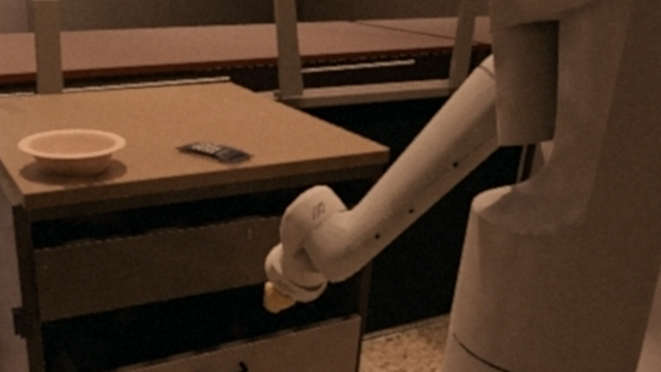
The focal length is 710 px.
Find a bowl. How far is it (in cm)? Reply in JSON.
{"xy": [66, 148], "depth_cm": 113.1}
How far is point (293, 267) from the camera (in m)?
0.996
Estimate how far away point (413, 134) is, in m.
2.157
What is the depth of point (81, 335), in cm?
149.1
